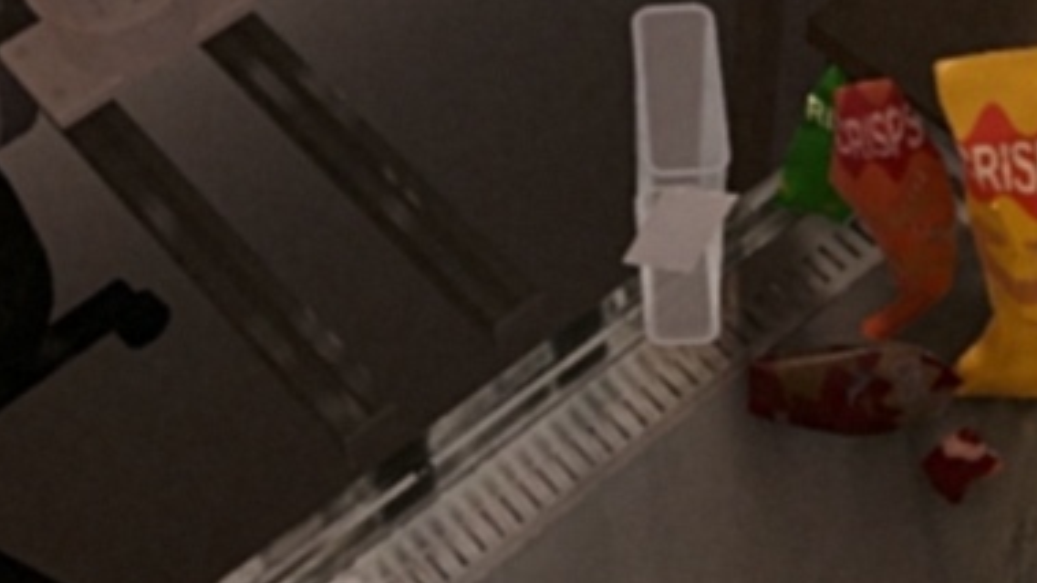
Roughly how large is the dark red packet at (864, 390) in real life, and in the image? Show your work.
True size ≈ 9.7 cm
Edges: (749, 390), (956, 390)
Size in pixels = 956 − 749 = 207 px
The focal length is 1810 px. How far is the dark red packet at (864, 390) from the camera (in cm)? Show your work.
Depth = focal length × true size ÷ size in pixels = 1810 × 9.7 ÷ 207 = 84.8 cm
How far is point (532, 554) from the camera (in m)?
0.860
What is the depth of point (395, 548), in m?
0.858
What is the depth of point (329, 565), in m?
0.853
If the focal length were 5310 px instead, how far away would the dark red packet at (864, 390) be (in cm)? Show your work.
Depth = focal length × true size ÷ size in pixels = 5310 × 9.7 ÷ 207 = 248.8 cm
